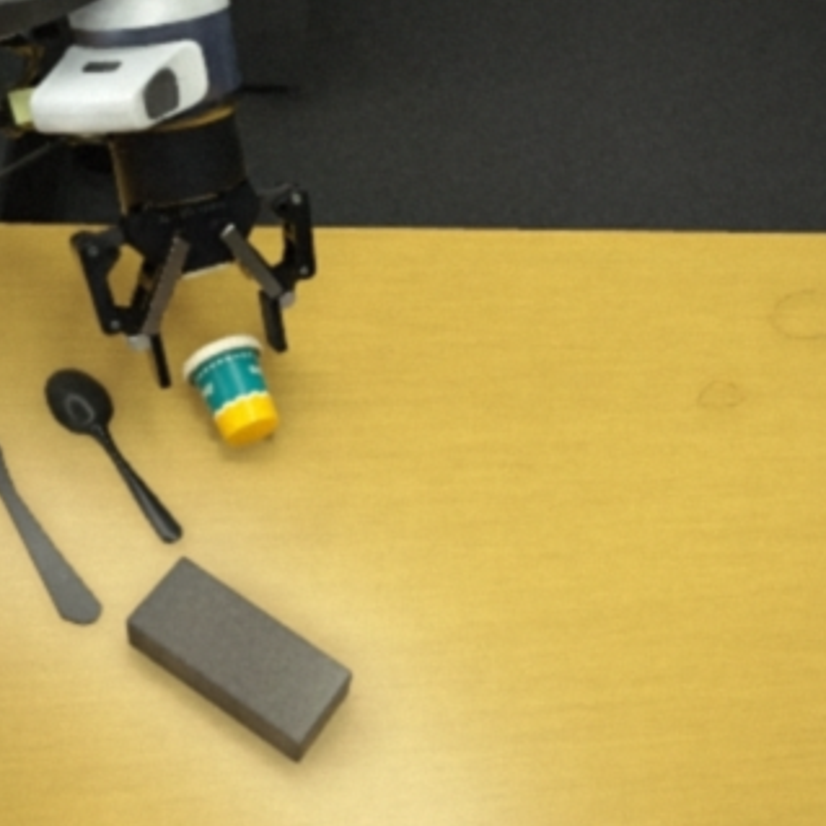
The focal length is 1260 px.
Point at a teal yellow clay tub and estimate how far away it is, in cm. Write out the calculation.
Position in the image: (239, 402)
Edge pixels: (218, 354), (260, 437)
Span in pixels = sqrt((260 - 218)^2 + (437 - 354)^2) = 93 px
Actual span ≈ 5.9 cm
Depth = focal length * actual span / span in pixels = 1260 * 5.9 / 93 = 79.9 cm
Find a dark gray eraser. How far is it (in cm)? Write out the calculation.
Position in the image: (273, 664)
Edge pixels: (149, 593), (328, 721)
Span in pixels = sqrt((328 - 149)^2 + (721 - 593)^2) = 220 px
Actual span ≈ 12.4 cm
Depth = focal length * actual span / span in pixels = 1260 * 12.4 / 220 = 71.0 cm
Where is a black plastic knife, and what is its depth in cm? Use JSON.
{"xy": [58, 581], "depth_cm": 73.5}
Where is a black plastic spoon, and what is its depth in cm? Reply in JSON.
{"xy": [78, 392], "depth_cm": 80.5}
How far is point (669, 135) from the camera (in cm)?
257.7
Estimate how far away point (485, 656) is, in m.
0.757
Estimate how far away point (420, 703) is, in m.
0.732
